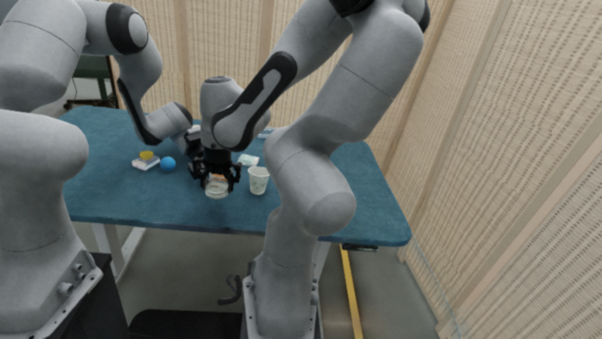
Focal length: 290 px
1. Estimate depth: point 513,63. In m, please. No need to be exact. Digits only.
1.15
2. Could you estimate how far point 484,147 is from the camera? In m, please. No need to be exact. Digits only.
1.27
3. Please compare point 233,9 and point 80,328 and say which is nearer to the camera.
point 80,328
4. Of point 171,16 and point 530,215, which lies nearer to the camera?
point 530,215
